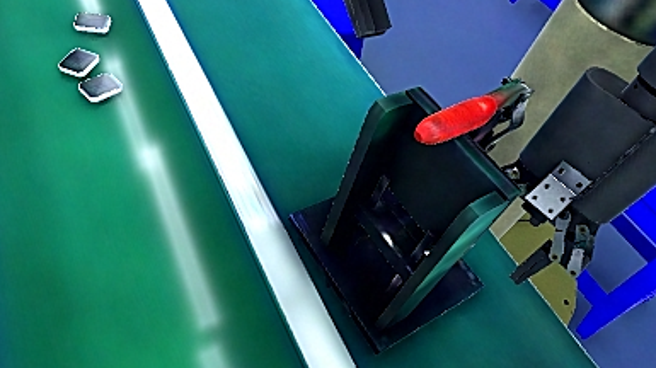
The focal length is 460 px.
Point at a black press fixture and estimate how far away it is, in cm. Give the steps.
Position in the image: (418, 176)
Edges: (375, 100), (471, 248)
Size in the image = √((471 - 375)² + (248 - 100)²) = 176 px
True size ≈ 13.9 cm
Distance from the camera = focal length · true size / size in the image = 460 · 13.9 / 176 = 36.3 cm
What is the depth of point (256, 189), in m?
0.56
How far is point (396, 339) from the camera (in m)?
0.47
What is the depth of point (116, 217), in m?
0.51
